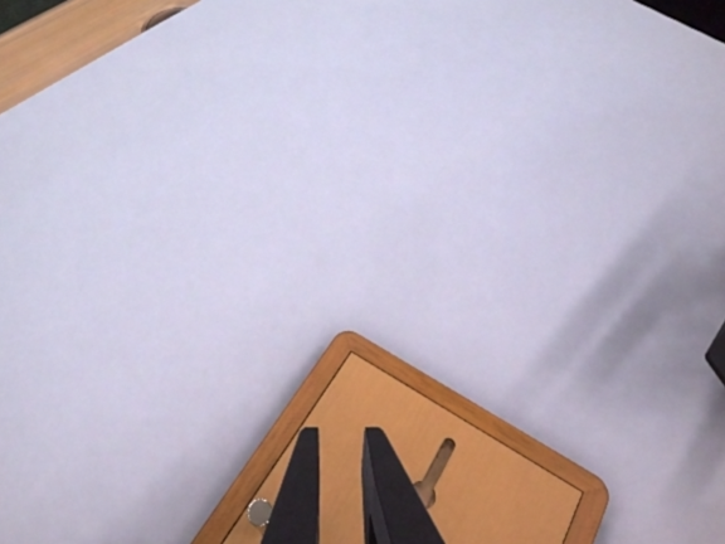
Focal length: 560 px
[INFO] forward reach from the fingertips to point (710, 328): 0.134m
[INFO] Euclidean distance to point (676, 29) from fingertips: 0.418m
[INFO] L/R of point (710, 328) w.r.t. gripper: right
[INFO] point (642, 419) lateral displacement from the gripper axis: right 0.140m
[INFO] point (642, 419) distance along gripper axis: 0.093m
